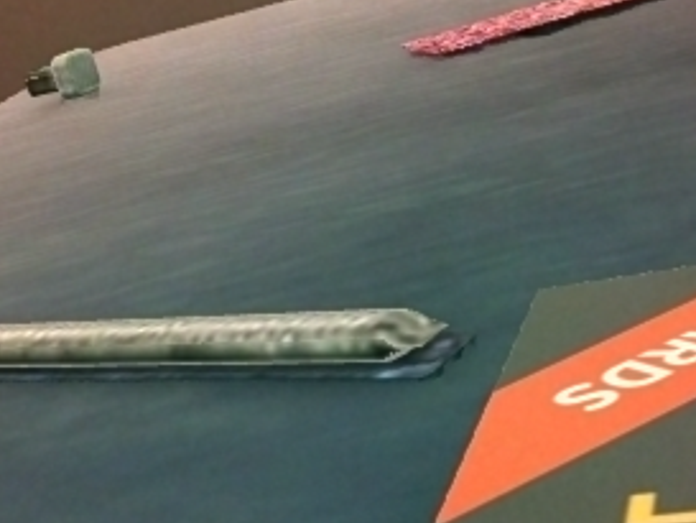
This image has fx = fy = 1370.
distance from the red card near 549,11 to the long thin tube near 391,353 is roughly 34.7 centimeters
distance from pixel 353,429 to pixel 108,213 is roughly 20.8 centimeters
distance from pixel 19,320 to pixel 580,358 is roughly 17.3 centimeters
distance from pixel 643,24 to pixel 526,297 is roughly 26.0 centimeters
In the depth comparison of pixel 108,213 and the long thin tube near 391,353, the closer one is the long thin tube near 391,353.
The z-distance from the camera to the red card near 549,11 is 51.8 centimeters.
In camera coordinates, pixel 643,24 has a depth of 45.0 centimeters.
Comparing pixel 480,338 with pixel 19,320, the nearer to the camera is pixel 480,338.
